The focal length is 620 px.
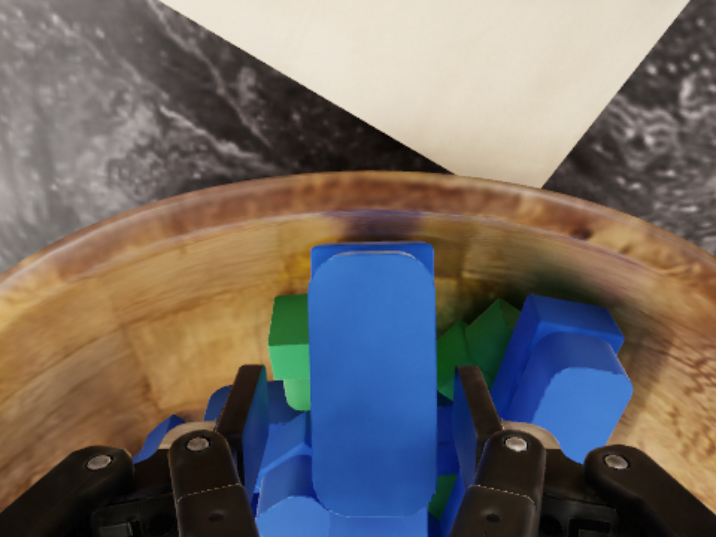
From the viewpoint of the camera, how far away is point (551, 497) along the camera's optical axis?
123 millimetres

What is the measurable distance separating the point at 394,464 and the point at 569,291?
127mm

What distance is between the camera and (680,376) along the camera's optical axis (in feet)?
0.77

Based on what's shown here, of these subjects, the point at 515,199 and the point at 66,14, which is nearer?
the point at 515,199

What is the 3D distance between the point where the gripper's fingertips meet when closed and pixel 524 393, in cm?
7.1

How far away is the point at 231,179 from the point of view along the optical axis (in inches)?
9.58

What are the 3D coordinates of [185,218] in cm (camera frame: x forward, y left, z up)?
(15.0, 4.1, 1.2)

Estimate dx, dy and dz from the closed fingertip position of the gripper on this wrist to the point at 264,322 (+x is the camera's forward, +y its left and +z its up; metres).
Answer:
(0.094, 0.041, 0.011)

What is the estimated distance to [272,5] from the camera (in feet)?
0.51

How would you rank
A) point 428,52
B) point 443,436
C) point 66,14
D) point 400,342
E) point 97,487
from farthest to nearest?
point 443,436 > point 66,14 > point 428,52 > point 400,342 > point 97,487

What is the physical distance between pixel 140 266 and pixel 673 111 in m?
0.20

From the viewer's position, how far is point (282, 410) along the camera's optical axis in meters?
0.27

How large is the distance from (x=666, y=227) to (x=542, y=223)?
0.431 ft

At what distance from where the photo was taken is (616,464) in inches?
4.78

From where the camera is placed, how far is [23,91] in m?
0.23

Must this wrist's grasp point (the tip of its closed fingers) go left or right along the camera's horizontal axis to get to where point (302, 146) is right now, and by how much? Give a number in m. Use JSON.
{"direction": "left", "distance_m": 0.022}

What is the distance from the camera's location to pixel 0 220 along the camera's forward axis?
0.25 meters

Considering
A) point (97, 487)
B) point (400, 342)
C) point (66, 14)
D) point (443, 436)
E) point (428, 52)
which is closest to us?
point (97, 487)

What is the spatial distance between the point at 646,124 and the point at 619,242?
3.98 inches

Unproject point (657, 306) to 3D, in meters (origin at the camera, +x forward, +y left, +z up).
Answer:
(0.205, -0.099, -0.013)

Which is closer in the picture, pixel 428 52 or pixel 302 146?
pixel 428 52

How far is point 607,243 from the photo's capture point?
15.7 cm

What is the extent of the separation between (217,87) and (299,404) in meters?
0.13

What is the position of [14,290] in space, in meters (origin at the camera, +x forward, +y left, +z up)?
(0.160, 0.087, -0.005)

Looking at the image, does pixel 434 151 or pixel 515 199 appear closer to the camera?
pixel 515 199

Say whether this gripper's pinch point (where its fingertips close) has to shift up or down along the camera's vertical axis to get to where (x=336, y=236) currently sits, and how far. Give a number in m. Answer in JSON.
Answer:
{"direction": "up", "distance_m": 0.046}

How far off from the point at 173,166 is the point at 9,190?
6.6cm
